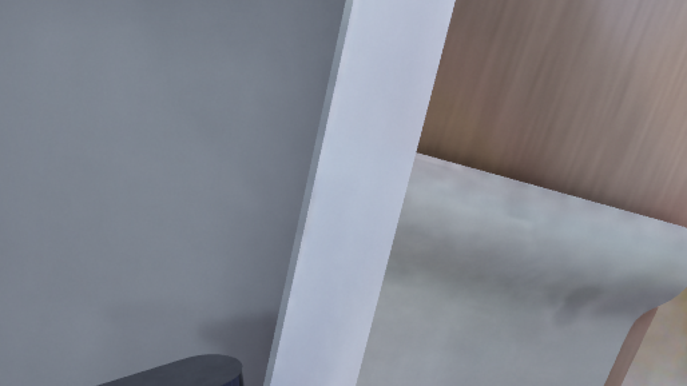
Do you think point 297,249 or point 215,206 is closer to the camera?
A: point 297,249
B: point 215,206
A
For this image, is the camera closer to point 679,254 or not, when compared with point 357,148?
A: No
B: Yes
A
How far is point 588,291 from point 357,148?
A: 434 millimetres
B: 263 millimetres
A
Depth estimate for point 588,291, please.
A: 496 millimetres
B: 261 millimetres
A
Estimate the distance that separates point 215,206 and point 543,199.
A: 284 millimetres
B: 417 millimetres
A
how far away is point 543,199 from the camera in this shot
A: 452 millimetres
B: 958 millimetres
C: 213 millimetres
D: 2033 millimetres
A
